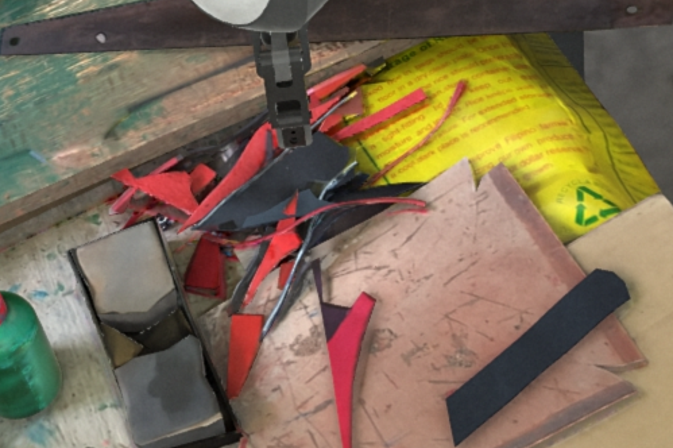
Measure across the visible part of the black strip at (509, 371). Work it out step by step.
Real size ≈ 15.4 cm
Edge pixels: (449, 423), (620, 277)
Apparent size = √((620 - 449)² + (423 - 277)²) = 225 px
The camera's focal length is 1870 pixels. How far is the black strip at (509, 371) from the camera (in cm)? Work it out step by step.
Distance from the camera = focal length · real size / apparent size = 1870 · 15.4 / 225 = 128.0 cm
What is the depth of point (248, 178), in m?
1.350
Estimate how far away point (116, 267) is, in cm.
128.9
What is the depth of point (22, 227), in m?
1.358
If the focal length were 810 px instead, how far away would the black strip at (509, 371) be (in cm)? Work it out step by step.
Distance from the camera = focal length · real size / apparent size = 810 · 15.4 / 225 = 55.4 cm
